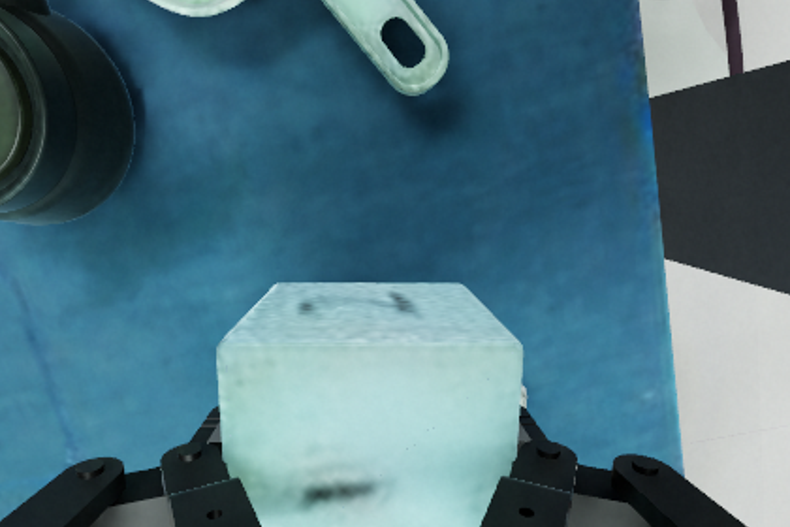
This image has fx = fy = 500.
> What distance along the pointing axis separates the jaws from the black kettle near (46, 57) in cm?
roughly 5.9cm
> I'd like to know the vertical offset, gripper frame, from my fingers' line to the black kettle near (46, 57). [cm]
11.6cm up
> Exercise: find the lateral displacement from the fingertips to the black kettle near (46, 57). [cm]
11.9cm to the left
